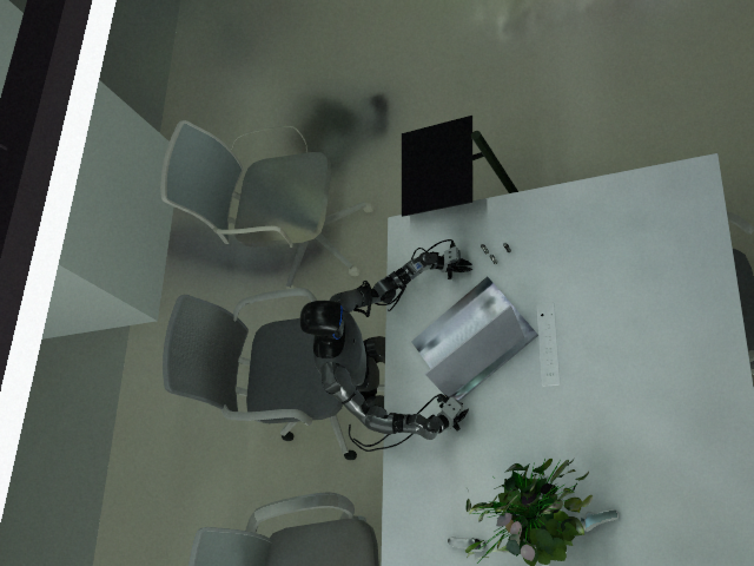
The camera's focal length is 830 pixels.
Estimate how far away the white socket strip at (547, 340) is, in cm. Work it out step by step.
True span: about 29.1 cm
Edges: (545, 303), (550, 385)
Apparent span = sqrt((550 - 545)^2 + (385 - 303)^2) = 82 px
Depth = focal length * true span / apparent span = 830 * 29.1 / 82 = 294.5 cm
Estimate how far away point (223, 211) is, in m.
3.934
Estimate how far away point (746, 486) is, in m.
2.390
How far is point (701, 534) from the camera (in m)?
2.387
